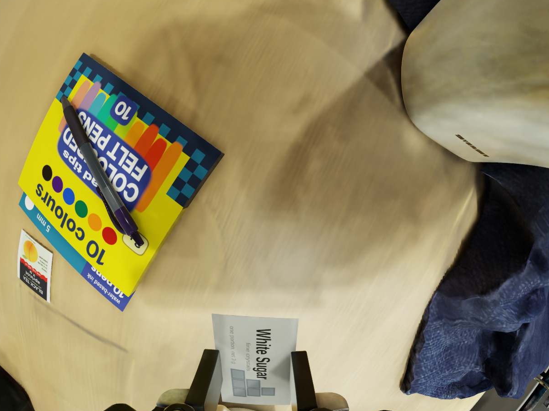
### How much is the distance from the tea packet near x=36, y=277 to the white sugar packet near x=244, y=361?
roughly 24.9 cm

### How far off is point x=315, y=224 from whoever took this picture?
Approximately 19.7 cm.

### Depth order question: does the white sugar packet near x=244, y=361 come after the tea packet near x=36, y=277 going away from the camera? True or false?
False

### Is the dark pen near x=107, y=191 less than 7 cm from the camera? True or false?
False

